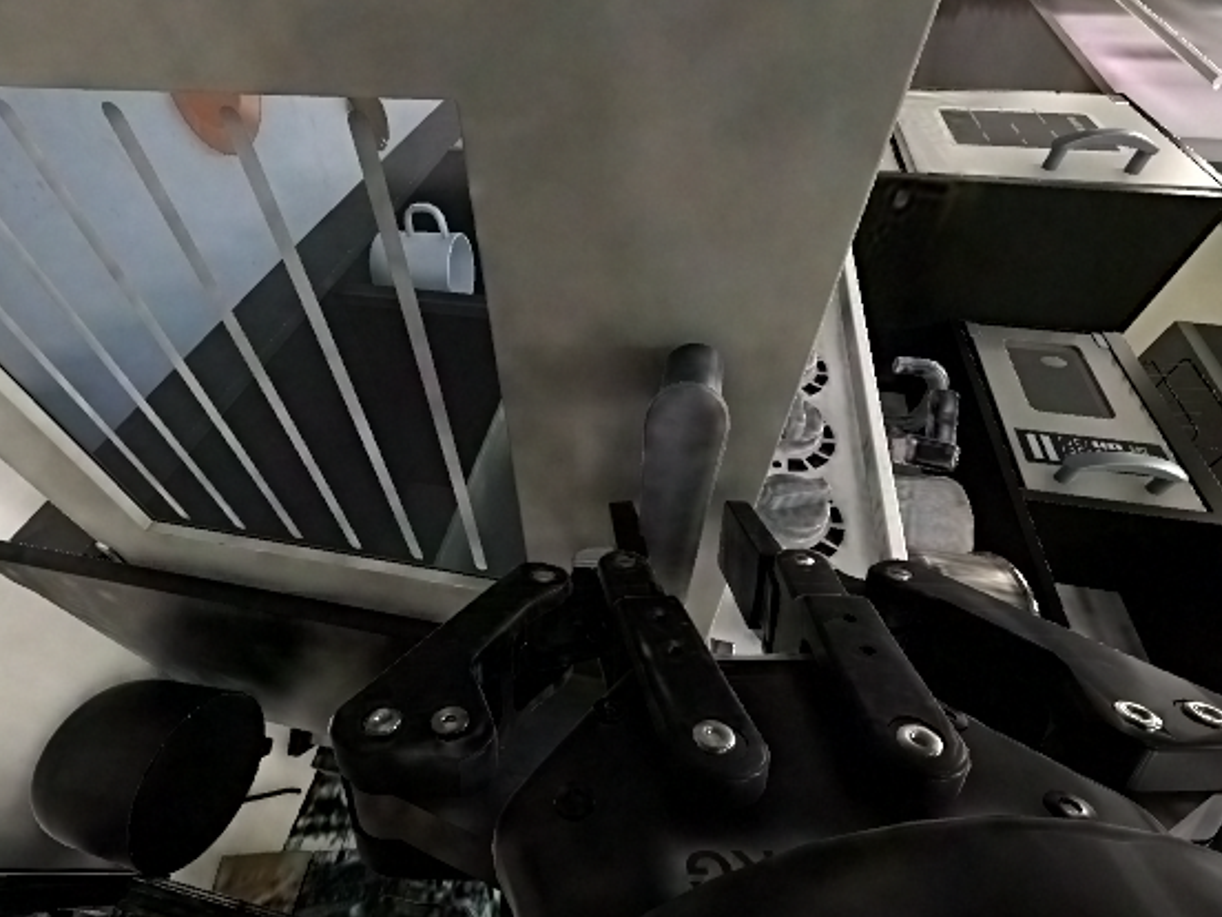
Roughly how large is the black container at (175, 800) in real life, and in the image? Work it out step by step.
True size ≈ 14.6 cm
Edges: (65, 719), (236, 812)
Apparent size = √((236 - 65)² + (812 - 719)²) = 195 px
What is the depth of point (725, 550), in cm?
16.2
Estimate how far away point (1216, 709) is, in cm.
7.9
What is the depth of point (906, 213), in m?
0.61
